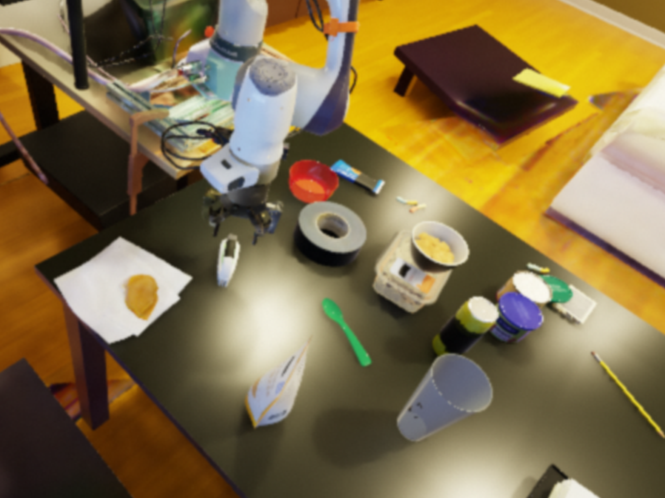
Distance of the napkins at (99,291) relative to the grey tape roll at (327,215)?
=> Going straight from the grey tape roll at (327,215) to the napkins at (99,291) covers 52.0 centimetres.
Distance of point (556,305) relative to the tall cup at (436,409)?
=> Going straight from the tall cup at (436,409) to point (556,305) covers 56.5 centimetres.
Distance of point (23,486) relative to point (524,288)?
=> Going straight from point (524,288) to point (23,486) covers 110.1 centimetres.
